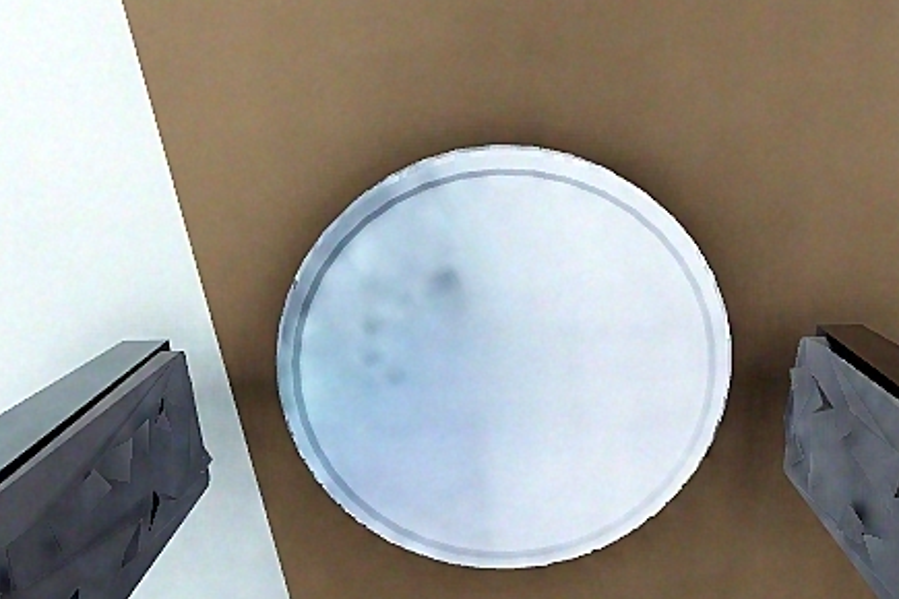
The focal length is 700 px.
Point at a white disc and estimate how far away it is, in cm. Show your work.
Location: (406, 350)
Edge pixels: (349, 513), (658, 204)
Size in pixels = sqrt((658 - 349)^2 + (513 - 204)^2) = 437 px
True size: about 4.9 cm
Depth = focal length * true size / size in pixels = 700 * 4.9 / 437 = 7.8 cm
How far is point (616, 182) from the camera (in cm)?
6.9
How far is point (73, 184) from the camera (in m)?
0.07
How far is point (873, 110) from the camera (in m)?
0.07
